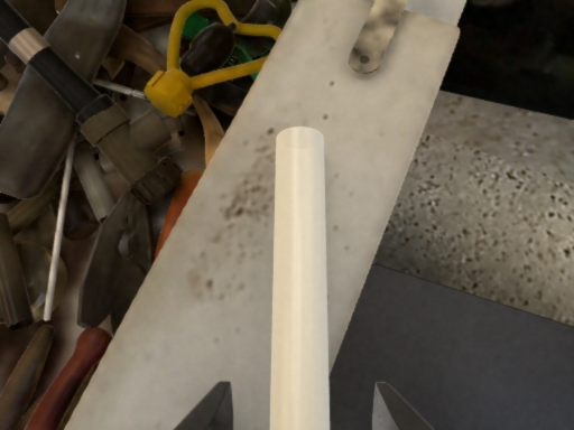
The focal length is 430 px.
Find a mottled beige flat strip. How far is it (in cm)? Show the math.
Pixel: (385, 28)
Opposite edges: (362, 27), (391, 39)
Span in pixels = √((391 - 362)² + (39 - 27)²) = 31 px
True span ≈ 1.3 cm
Depth = focal length · true span / span in pixels = 430 · 1.3 / 31 = 18.0 cm
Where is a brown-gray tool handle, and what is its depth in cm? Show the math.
Pixel: (22, 392)
Opposite edges: (12, 371), (36, 382)
Span in pixels = √((36 - 12)² + (382 - 371)²) = 26 px
True span ≈ 1.5 cm
Depth = focal length · true span / span in pixels = 430 · 1.5 / 26 = 24.8 cm
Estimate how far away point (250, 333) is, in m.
0.138
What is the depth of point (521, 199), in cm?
85.3
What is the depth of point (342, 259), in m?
0.145
